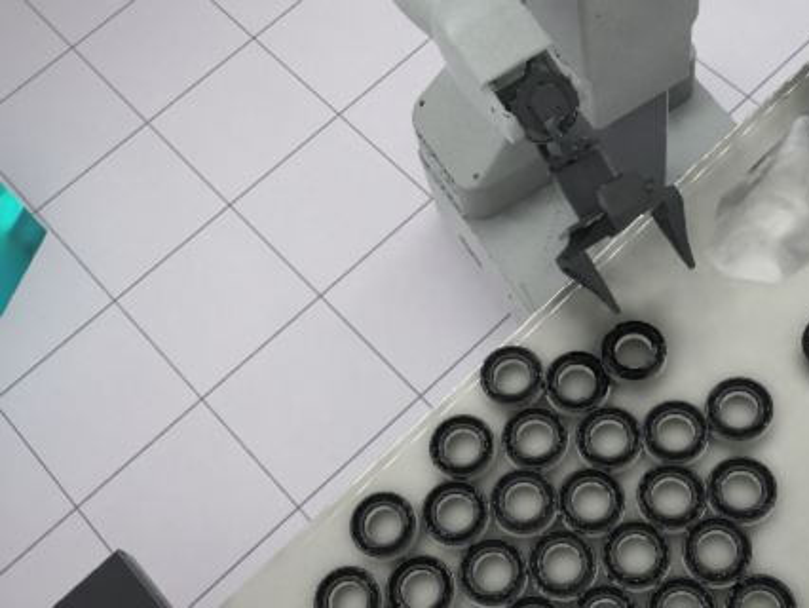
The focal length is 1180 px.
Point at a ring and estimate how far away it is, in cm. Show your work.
Location: (694, 588)
Endpoints: (651, 591), (712, 591)
Span in the image = 712 − 651 = 61 px
Physical span ≈ 6.1 cm
Depth = focal length × physical span ÷ span in the image = 1180 × 6.1 ÷ 61 = 118.0 cm
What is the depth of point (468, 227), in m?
2.06
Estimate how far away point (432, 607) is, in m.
1.22
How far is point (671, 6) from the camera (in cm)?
152.4
